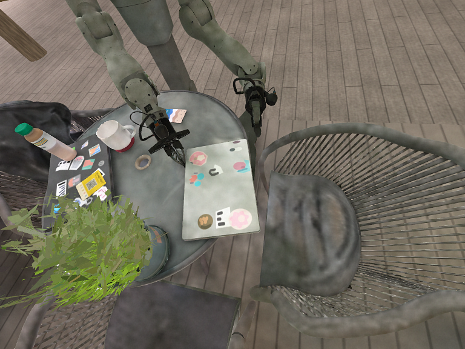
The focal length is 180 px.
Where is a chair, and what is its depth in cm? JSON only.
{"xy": [169, 319], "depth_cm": 69.0}
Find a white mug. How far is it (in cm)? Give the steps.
Pixel: (105, 132)
Endpoints: (107, 146), (120, 124)
Apparent size = sqrt((120 - 107)**2 + (146 - 124)**2) = 26 px
Physical size ~ 9.7 cm
Depth = focal length * physical size / apparent size = 180 * 9.7 / 26 = 67.2 cm
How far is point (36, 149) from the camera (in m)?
0.792
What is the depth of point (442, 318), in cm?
85.0
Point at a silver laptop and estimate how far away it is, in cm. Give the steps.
Pixel: (217, 188)
Endpoints: (184, 193), (254, 185)
Apparent size = sqrt((254 - 184)**2 + (193 - 185)**2) = 70 px
Physical size ~ 22.1 cm
Depth = focal length * physical size / apparent size = 180 * 22.1 / 70 = 56.8 cm
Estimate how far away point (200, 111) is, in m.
0.752
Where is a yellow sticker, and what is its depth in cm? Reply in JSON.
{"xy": [95, 185], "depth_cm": 63.0}
